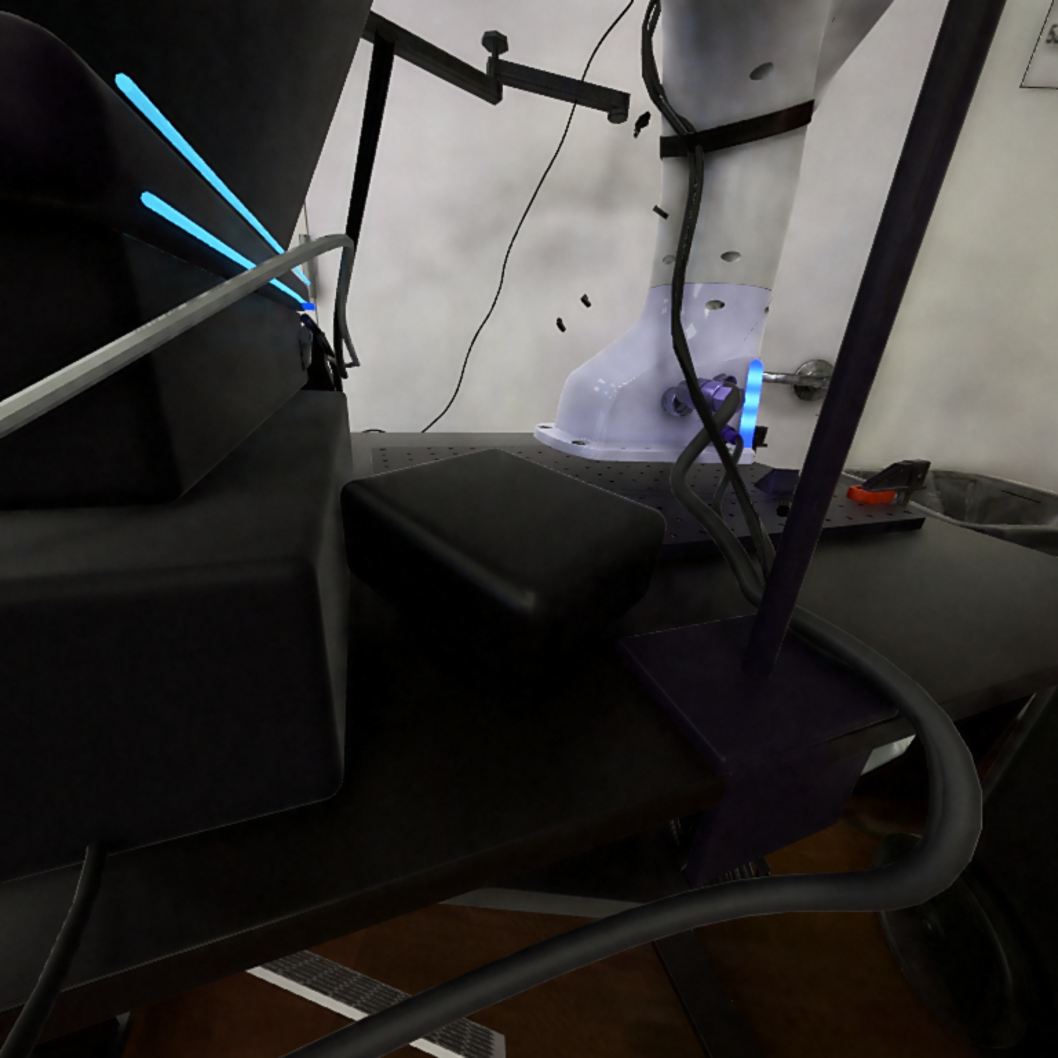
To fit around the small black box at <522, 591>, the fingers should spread 11.5 cm.
